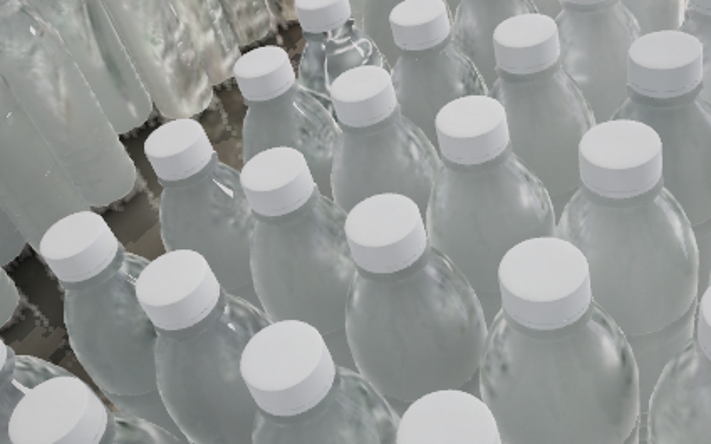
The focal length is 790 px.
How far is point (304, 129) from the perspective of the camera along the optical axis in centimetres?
39.9

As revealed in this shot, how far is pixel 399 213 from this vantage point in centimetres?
28.6

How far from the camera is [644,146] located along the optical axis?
0.279 meters

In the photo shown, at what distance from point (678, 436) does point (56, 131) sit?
531 millimetres

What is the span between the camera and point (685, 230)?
0.300 metres

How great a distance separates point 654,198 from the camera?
0.286 metres

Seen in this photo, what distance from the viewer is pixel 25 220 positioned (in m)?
0.626

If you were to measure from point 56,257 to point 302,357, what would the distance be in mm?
126

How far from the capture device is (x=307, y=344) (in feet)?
0.832

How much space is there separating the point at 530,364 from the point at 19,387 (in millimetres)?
194

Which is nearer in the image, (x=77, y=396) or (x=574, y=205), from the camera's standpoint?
(x=77, y=396)

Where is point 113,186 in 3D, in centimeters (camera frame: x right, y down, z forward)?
(-20.9, -3.0, 68.0)

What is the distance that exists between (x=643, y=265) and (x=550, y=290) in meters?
0.067

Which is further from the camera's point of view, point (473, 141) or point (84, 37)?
point (84, 37)

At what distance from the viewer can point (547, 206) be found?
34.0 centimetres

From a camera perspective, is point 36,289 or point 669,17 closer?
point 669,17

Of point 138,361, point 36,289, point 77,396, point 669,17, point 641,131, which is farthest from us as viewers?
point 36,289

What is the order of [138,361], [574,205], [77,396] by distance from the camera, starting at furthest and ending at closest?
[138,361] → [574,205] → [77,396]

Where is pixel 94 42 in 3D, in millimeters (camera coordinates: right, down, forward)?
(-234, -161, 705)

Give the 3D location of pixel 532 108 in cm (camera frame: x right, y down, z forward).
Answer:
(8.0, -5.2, 35.8)

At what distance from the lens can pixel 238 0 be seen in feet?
2.631

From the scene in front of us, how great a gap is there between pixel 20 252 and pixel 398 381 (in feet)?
1.574

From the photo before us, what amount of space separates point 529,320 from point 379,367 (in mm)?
77
